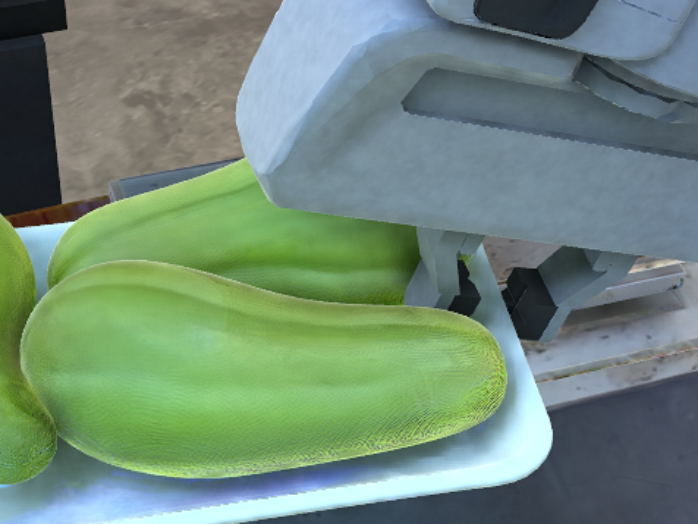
Which of the two, pixel 129,446 or pixel 110,107, is further from the camera? Return JSON.
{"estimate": "pixel 110,107"}
Which of the two, pixel 389,172 or pixel 645,417, is further from the camera? Return JSON.
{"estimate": "pixel 645,417"}
Which of the two, pixel 508,110 or pixel 204,121, is further from the camera? Return JSON.
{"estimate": "pixel 204,121"}
